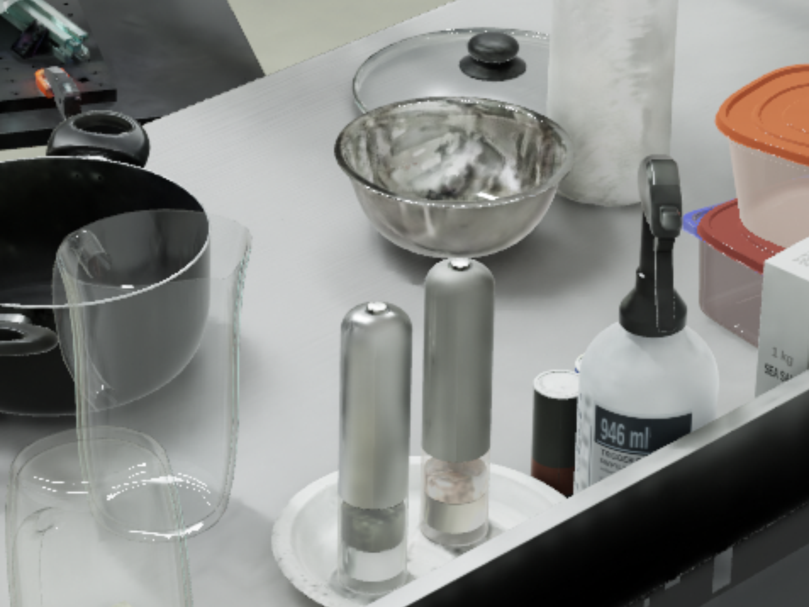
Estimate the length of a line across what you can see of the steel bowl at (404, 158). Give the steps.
Actual span ≈ 17.5 cm
Edge pixels: (349, 178), (564, 178)
Span in the image = 564 - 349 = 215 px
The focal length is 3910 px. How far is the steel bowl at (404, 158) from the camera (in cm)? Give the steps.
Depth = focal length × actual span / span in the image = 3910 × 17.5 / 215 = 318.3 cm
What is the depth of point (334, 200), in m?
3.29
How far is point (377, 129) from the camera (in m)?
3.27
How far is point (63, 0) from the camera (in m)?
3.68
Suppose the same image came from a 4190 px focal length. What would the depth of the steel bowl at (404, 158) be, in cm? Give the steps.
Depth = focal length × actual span / span in the image = 4190 × 17.5 / 215 = 341.0 cm
